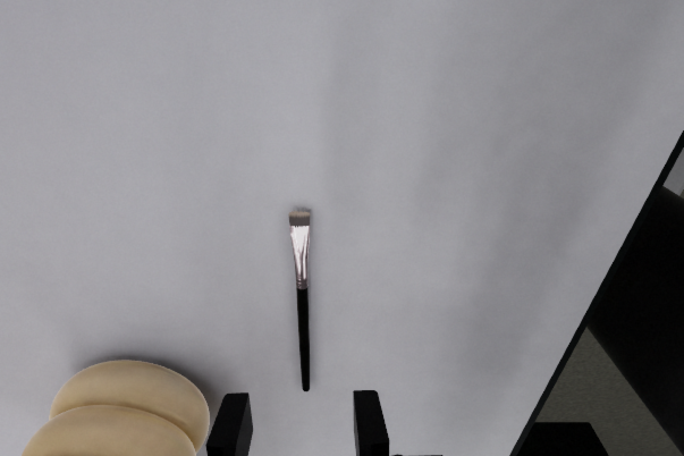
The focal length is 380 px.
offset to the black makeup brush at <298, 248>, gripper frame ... Left by 0.6 cm / up by 1.7 cm / forward by 9.4 cm
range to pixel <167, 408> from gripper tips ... 16.3 cm
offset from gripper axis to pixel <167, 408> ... Left by 9.1 cm / down by 9.4 cm
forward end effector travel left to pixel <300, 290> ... 10.0 cm
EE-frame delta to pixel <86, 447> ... Left by 12.1 cm / down by 8.7 cm / forward by 6.4 cm
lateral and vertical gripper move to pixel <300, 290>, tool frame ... Left by 0.6 cm / down by 1.1 cm
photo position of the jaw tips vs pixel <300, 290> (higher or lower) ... Lower
